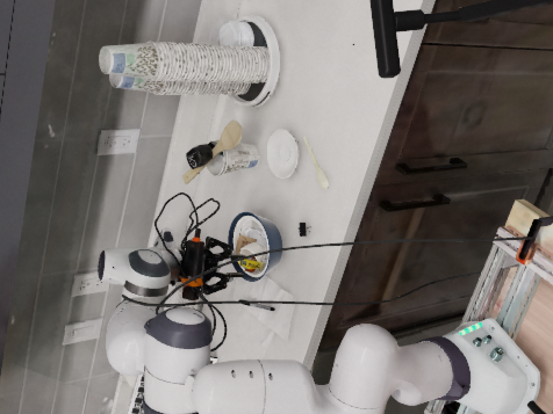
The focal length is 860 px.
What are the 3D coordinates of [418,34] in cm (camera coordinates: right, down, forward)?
(29.5, -35.9, 176.6)

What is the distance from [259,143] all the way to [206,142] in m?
0.242

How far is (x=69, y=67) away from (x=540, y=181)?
51.41 inches

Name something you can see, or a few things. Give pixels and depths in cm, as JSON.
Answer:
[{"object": "cabinet door", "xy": [447, 137], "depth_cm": 203.5}, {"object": "small white plate", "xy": [278, 161], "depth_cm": 212.8}]

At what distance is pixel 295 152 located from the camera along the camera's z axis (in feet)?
6.793

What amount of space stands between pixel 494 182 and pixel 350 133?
53.3 cm

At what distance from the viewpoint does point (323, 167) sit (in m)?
2.008

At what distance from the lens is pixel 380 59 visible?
1328mm

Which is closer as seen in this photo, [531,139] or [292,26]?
[292,26]

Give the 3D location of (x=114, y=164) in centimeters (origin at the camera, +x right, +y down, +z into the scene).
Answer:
(-42.4, -11.3, 226.7)

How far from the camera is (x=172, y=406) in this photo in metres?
1.490

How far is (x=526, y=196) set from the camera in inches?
94.05

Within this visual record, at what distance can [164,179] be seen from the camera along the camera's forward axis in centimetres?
238.0

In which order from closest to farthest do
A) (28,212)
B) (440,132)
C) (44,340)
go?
(440,132)
(28,212)
(44,340)

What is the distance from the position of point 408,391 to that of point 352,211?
1.633 feet

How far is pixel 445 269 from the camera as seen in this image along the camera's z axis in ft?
7.710

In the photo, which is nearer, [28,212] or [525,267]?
[525,267]

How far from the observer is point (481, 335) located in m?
1.701
